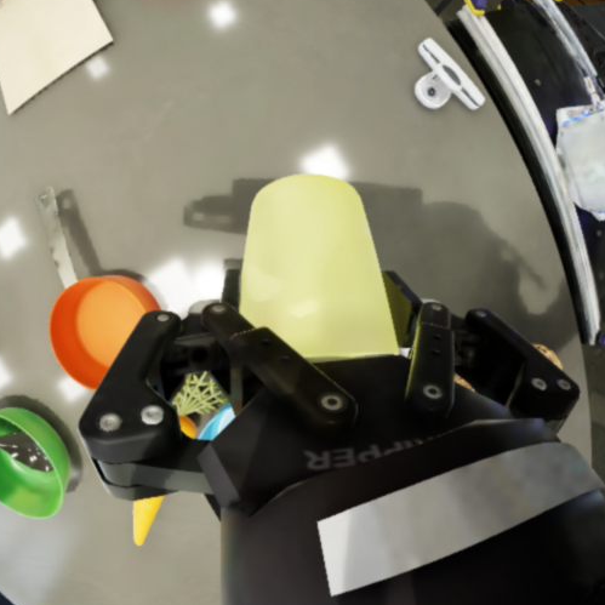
<question>Based on this photo, what's the distance between the orange-red round container at pixel x=96, y=301 and the cream paper napkin at pixel x=67, y=29?</question>
<answer>27.3 cm.</answer>
<question>How long would a straight line from the spot at x=170, y=321 to the spot at x=85, y=291 be?</question>
<answer>20.5 cm.</answer>
<question>What's the distance to the orange-red round container at pixel x=96, y=301 from the camera position?</question>
<answer>26.1 cm.</answer>
